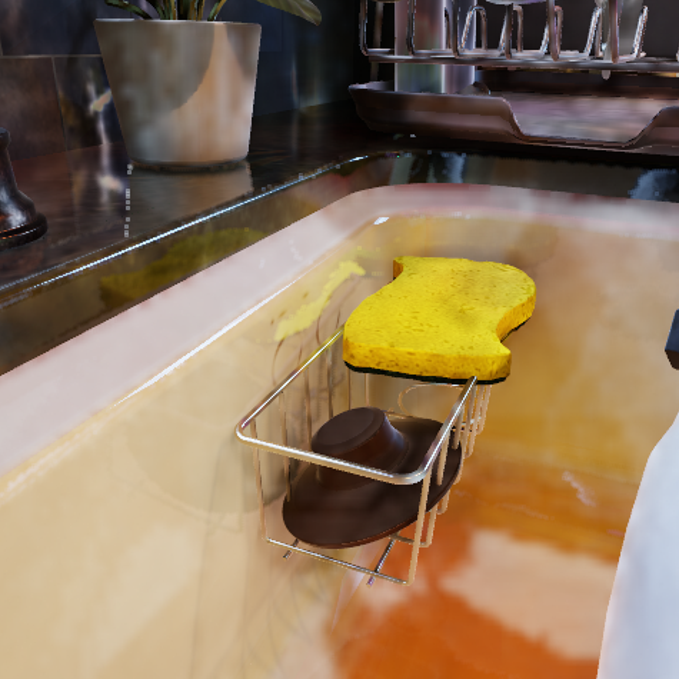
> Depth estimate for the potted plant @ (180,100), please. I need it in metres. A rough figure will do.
~0.30 m.
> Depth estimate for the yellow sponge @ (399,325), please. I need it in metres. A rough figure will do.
~0.30 m.
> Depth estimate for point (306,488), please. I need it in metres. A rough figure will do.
~0.29 m.
